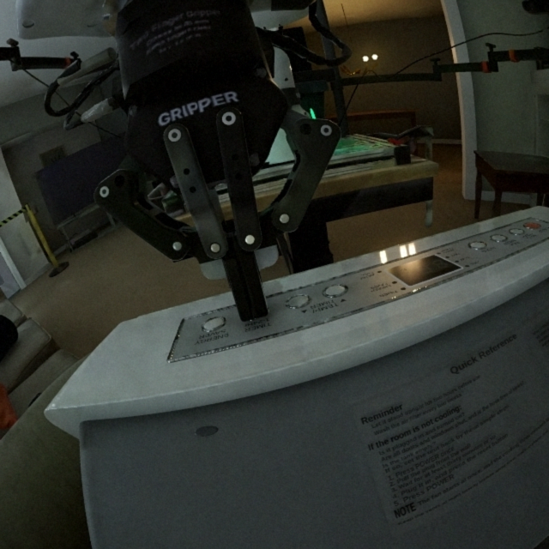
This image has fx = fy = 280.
> What's the range from the camera to the wooden table seen at (512,171)?
A: 14.2 centimetres B: 27.8 centimetres C: 107.3 centimetres D: 54.7 centimetres
C
> Between point (544,431) and the wooden table seen at (512,171), how far is it?
A: 294.0 centimetres B: 165.1 centimetres
B
> Estimate the camera's range to point (119,1).
A: 4.5 centimetres B: 7.6 centimetres
B
> How far is point (342,519) from where the picture was taken?
A: 7.9 centimetres B: 3.7 centimetres C: 16.8 centimetres
A
> Distance, point (471,455) to point (354,436)?
A: 3.1 centimetres B: 9.7 centimetres C: 5.5 centimetres
C
> Estimate the camera's range to point (471,455).
A: 16.9 centimetres B: 70.3 centimetres C: 34.4 centimetres D: 8.3 centimetres
D
